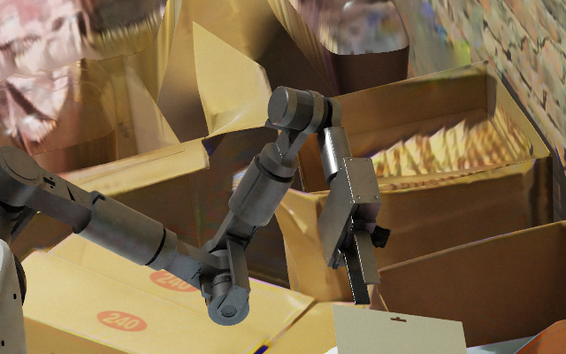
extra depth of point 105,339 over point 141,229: 0.88 m
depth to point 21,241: 4.66 m
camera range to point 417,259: 3.95 m
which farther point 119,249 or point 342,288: point 342,288
